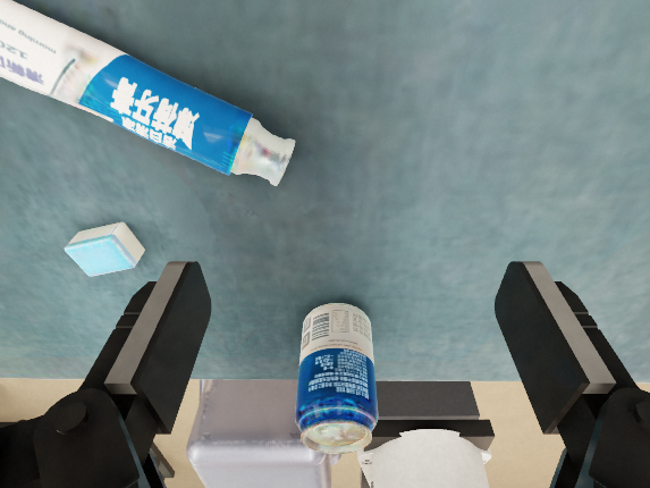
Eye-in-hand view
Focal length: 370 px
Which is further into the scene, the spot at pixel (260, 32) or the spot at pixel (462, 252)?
the spot at pixel (462, 252)
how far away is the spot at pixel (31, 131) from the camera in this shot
25.6 cm
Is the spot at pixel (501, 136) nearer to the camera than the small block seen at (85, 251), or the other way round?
the spot at pixel (501, 136)
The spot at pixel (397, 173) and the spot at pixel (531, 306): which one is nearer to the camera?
the spot at pixel (531, 306)
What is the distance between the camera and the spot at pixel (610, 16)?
20.0 cm
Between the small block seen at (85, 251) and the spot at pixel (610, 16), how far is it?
37.8 cm
